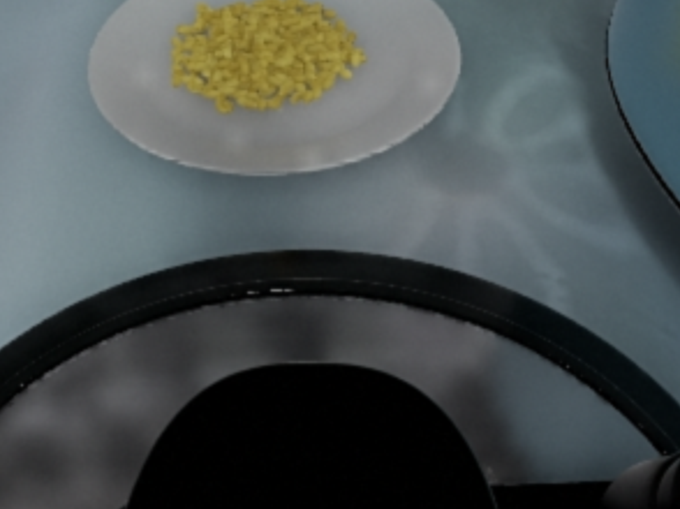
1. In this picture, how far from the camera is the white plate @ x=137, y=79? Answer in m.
0.275
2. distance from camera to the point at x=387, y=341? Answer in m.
0.171
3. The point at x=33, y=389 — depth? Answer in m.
0.160
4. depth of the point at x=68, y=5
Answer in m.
0.326
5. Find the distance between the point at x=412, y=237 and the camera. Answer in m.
0.242
